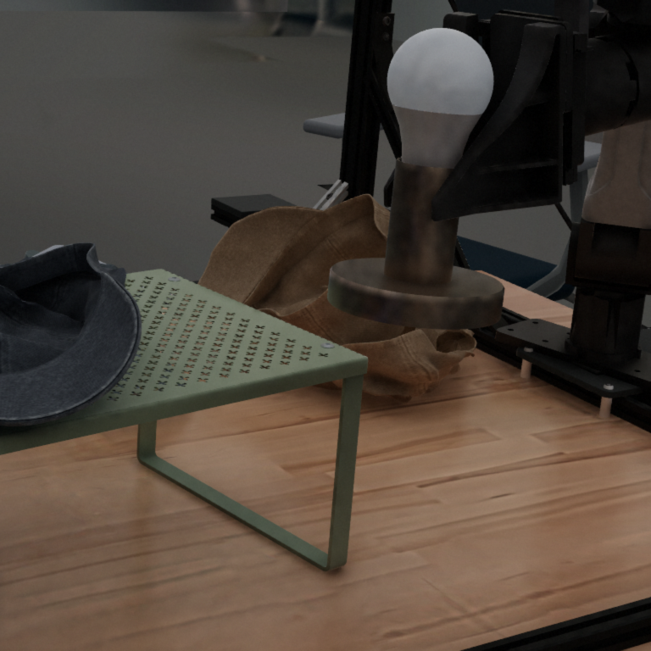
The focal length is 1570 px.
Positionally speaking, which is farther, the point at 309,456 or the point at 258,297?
the point at 258,297

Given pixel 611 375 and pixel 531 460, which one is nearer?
pixel 531 460

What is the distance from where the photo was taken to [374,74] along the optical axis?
1623 millimetres

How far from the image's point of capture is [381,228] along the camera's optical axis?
4.615 feet

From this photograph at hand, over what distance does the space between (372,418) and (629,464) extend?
8.52 inches

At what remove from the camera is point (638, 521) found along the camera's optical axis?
1163 mm

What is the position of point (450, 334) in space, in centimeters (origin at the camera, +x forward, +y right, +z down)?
(148.5, 11.8, 0.8)

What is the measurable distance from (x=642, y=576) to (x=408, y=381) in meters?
0.316

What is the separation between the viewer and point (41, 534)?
1065 millimetres

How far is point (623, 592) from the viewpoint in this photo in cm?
104.9

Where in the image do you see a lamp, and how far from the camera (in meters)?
[459, 301], 0.857 meters

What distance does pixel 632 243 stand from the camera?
135.5cm

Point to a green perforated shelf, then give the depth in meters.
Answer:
(200, 395), 0.916 meters

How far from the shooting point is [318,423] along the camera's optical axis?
1304mm

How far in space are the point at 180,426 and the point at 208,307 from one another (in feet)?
0.718

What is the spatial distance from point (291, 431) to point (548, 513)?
9.17 inches

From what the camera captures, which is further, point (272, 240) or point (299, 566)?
point (272, 240)

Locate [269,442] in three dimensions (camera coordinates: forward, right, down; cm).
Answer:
(125.4, -4.5, 9.4)

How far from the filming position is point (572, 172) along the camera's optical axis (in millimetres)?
903
